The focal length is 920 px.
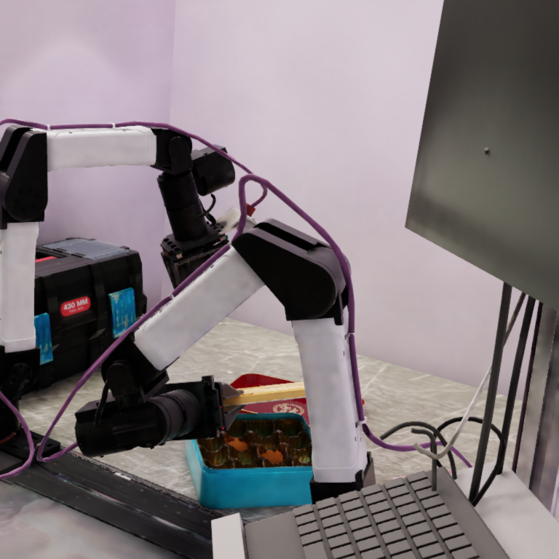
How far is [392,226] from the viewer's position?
182.3 centimetres

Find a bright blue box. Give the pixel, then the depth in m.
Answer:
[230,496], 1.263 m

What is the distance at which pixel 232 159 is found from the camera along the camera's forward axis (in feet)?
4.575

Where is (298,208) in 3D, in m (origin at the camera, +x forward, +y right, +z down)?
(0.958, 0.019, -0.074)

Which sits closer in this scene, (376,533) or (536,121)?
(536,121)

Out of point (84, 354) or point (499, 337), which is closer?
point (499, 337)

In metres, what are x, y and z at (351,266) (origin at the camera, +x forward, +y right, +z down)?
(1.890, 0.149, -0.026)

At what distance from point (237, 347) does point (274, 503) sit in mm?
648

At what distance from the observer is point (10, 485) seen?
1280mm

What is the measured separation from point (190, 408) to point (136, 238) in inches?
38.02

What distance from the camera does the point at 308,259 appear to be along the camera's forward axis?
0.973 metres

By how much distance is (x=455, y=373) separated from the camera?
181.1cm

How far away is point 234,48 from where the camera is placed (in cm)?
194.3

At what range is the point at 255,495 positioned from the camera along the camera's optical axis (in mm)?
1272

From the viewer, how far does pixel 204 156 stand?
4.778ft

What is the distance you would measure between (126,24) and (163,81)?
0.168 m

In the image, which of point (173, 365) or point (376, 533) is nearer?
point (376, 533)

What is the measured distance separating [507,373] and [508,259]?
1258mm
